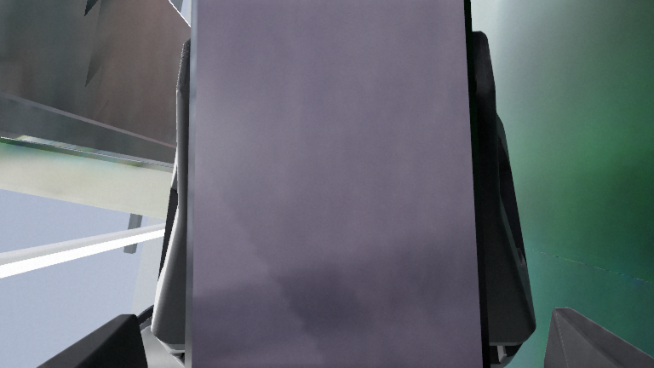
(1) How far away from the viewer does the spot at pixel <429, 186> sit? In millimeters, please. Return JSON.
Solution: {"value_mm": 115}
(2) How far away from the viewer does the spot at pixel <256, 186> sit? In millimeters, please. Return JSON.
Solution: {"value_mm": 116}
(3) How far away from the viewer does the spot at pixel <397, 180> sit? In millimeters, please. Return JSON.
Solution: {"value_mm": 116}
